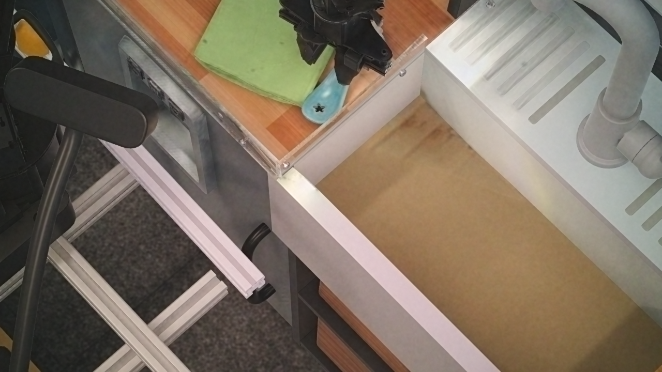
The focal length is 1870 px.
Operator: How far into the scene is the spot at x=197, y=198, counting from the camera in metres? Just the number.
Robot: 1.9
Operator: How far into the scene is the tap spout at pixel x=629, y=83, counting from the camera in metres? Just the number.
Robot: 1.4
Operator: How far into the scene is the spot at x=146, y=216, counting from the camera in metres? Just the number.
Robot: 2.0
